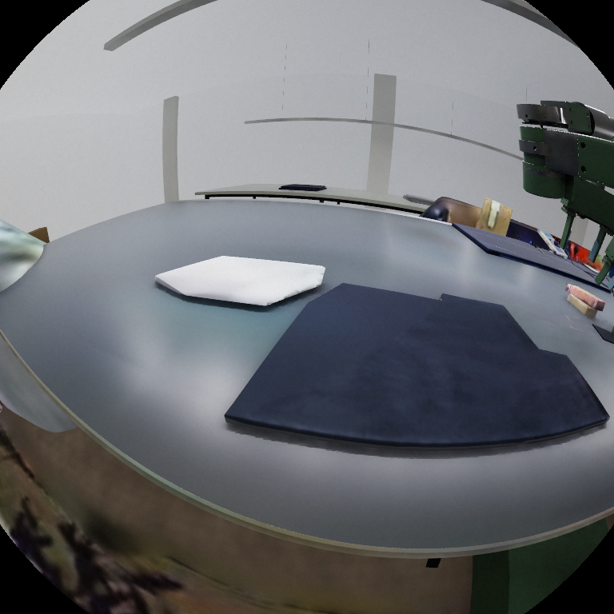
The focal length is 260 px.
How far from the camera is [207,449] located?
179 mm

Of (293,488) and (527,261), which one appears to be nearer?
(293,488)

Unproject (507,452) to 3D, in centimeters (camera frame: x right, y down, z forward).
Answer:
(19.1, 13.8, 16.8)

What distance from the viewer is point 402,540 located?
11.7 cm

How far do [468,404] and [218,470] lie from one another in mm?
236

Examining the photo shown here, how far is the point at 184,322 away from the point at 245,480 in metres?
0.242

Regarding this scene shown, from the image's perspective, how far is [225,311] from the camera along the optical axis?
368 millimetres

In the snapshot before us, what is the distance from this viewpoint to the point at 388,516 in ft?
0.446

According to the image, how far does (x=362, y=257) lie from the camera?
61.6 centimetres

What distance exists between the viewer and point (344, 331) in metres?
0.318

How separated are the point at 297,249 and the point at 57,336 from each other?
21.82 inches

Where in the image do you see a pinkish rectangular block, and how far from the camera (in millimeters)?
(600, 303), 382 millimeters

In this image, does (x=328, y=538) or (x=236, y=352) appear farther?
(x=236, y=352)

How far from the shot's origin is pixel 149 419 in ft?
0.638

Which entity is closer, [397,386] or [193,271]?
[397,386]

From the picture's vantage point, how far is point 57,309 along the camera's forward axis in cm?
33.5

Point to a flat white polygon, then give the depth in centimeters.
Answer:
(217, 281), 39.7 centimeters

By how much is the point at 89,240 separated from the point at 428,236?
1.408 metres

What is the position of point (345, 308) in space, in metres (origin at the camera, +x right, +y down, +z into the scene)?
(0.056, 0.002, 0.369)
